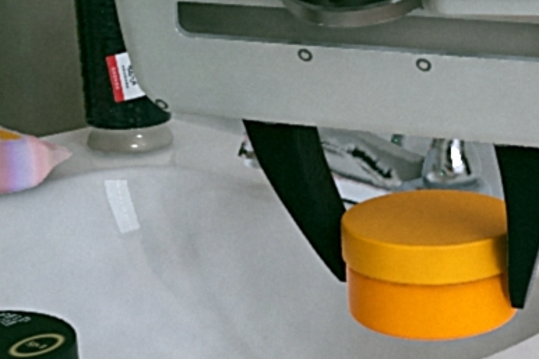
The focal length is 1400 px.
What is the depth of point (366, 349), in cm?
87.8
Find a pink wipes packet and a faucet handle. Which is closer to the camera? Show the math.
Pink wipes packet: at (14, 158), depth ≈ 90.9 cm
Faucet handle: at (453, 172), depth ≈ 82.6 cm
Compare the depths: 82.6 < 90.9
Closer to the camera: faucet handle
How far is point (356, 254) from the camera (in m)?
0.551
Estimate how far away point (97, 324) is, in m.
0.924
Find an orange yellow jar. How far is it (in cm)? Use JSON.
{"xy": [492, 301], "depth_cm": 55.3}
